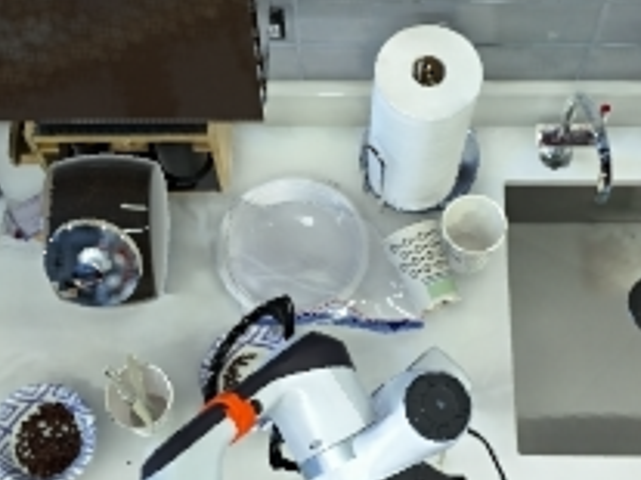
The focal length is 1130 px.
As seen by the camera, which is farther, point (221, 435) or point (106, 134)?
point (106, 134)

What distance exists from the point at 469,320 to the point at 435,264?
0.350 ft

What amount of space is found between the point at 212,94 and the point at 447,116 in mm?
444

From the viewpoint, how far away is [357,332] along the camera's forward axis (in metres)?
1.628

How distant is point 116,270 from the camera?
150.3 centimetres

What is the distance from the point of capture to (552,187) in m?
1.741

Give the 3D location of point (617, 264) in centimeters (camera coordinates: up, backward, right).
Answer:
(-4.0, -183.7, 48.2)

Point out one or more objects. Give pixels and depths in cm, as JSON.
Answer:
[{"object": "bowl", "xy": [32, 394], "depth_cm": 157.1}, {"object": "container", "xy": [109, 187], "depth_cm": 150.6}]

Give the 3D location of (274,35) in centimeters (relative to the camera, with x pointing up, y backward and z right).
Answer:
(28.1, -154.5, -6.4)

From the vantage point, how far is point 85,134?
5.029 ft

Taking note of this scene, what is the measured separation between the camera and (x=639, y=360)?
1.778 meters

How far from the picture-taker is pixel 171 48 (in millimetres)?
951

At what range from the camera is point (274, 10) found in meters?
1.488

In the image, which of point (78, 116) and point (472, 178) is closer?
point (78, 116)

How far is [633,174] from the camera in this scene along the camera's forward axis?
5.615ft

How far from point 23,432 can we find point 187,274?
1.058 feet

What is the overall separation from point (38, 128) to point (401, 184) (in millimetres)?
505
